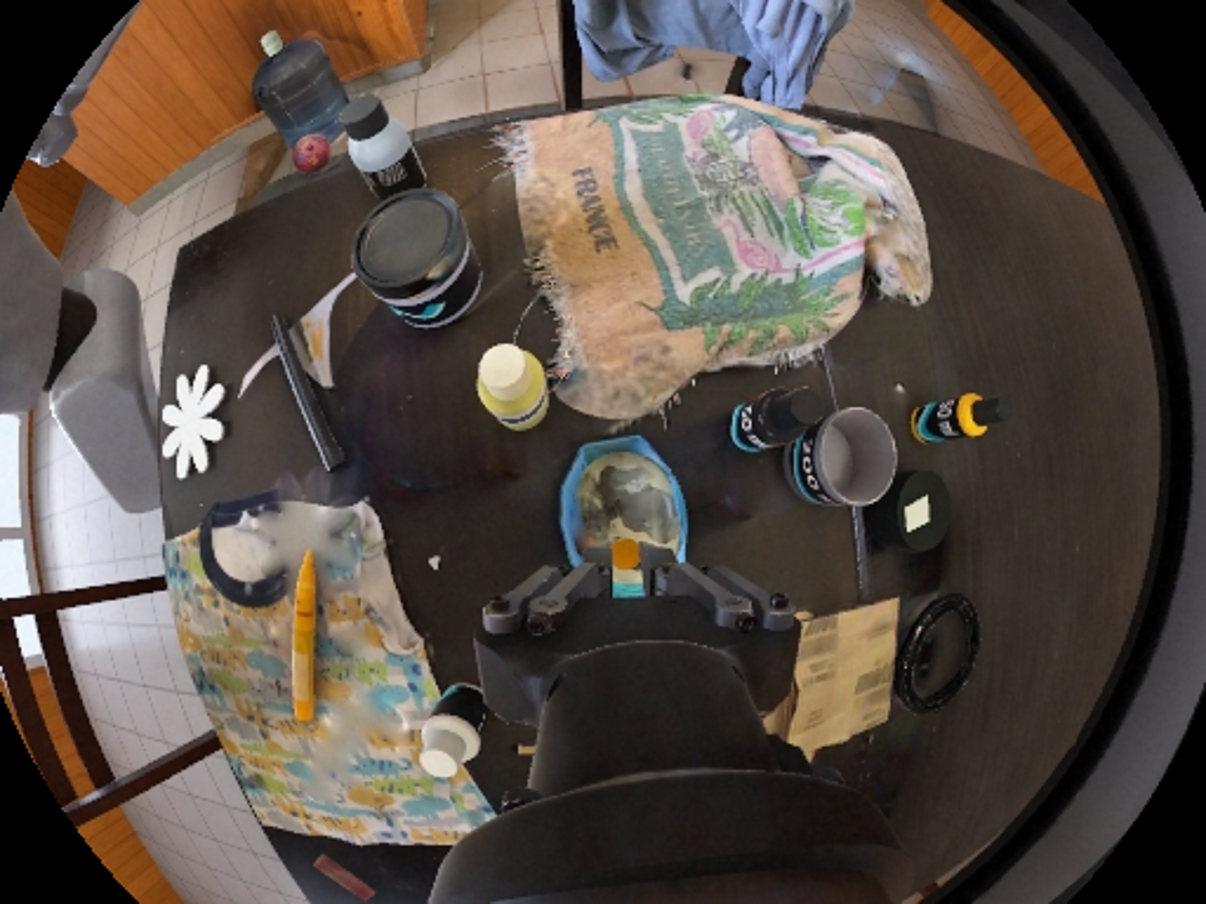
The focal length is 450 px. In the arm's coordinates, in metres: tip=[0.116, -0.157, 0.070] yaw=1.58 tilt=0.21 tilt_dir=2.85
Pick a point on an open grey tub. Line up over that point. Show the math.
Open grey tub: at (863, 464)
Where the gripper would land: (616, 535)
Offset right in the image ≈ 0.179 m
Offset up in the image ≈ 0.046 m
Image right, in the arm's axes = (cos(yaw), sin(yaw)) = (cos(1.58), sin(1.58)) = (-0.009, 1.000)
Image up, in the arm's axes = (-sin(yaw), cos(yaw)) = (-1.000, -0.009)
Move = offset right × image right + offset up × image up = 0.179 × (-0.009, 1.000) + 0.046 × (-1.000, -0.009) = (-0.048, 0.179) m
Target = tip + move = (0.116, -0.157) + (-0.048, 0.179) = (0.068, 0.022) m
Length of the move = √((-0.048)² + 0.179²) = 0.185 m
Lined up to begin with (within 0.02 m)? 0.185 ≥ 0.02, so no
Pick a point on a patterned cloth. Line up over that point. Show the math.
Patterned cloth: at (248, 580)
Where the gripper would land: (616, 535)
Offset right in the image ≈ -0.288 m
Offset up in the image ≈ -0.051 m
Image right, in the arm's axes = (cos(yaw), sin(yaw)) = (cos(1.58), sin(1.58)) = (-0.009, 1.000)
Image up, in the arm's axes = (-sin(yaw), cos(yaw)) = (-1.000, -0.009)
Move = offset right × image right + offset up × image up = -0.288 × (-0.009, 1.000) + (-0.051) × (-1.000, -0.009) = (0.054, -0.288) m
Target = tip + move = (0.116, -0.157) + (0.054, -0.288) = (0.170, -0.445) m
Length of the move = √(0.054² + (-0.288)²) = 0.293 m
Lined up to begin with (within 0.02 m)? 0.293 ≥ 0.02, so no
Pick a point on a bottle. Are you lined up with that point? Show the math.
Bottle: at (396, 170)
Where the gripper would land: (616, 535)
Offset right in the image ≈ -0.166 m
Offset up in the image ≈ 0.259 m
Image right, in the arm's axes = (cos(yaw), sin(yaw)) = (cos(1.58), sin(1.58)) = (-0.009, 1.000)
Image up, in the arm's axes = (-sin(yaw), cos(yaw)) = (-1.000, -0.009)
Move = offset right × image right + offset up × image up = -0.166 × (-0.009, 1.000) + 0.259 × (-1.000, -0.009) = (-0.258, -0.168) m
Target = tip + move = (0.116, -0.157) + (-0.258, -0.168) = (-0.142, -0.325) m
Length of the move = √((-0.258)² + (-0.168)²) = 0.308 m
Lined up (within 0.02 m)? 0.308 ≥ 0.02, so no
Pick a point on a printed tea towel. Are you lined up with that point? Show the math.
Printed tea towel: at (623, 201)
Where the gripper would land: (616, 535)
Offset right in the image ≈ 0.005 m
Offset up in the image ≈ 0.250 m
Image right, in the arm's axes = (cos(yaw), sin(yaw)) = (cos(1.58), sin(1.58)) = (-0.009, 1.000)
Image up, in the arm's axes = (-sin(yaw), cos(yaw)) = (-1.000, -0.009)
Move = offset right × image right + offset up × image up = 0.005 × (-0.009, 1.000) + 0.250 × (-1.000, -0.009) = (-0.250, 0.003) m
Target = tip + move = (0.116, -0.157) + (-0.250, 0.003) = (-0.134, -0.154) m
Length of the move = √((-0.250)² + 0.003²) = 0.250 m
Lined up (within 0.02 m)? 0.250 ≥ 0.02, so no
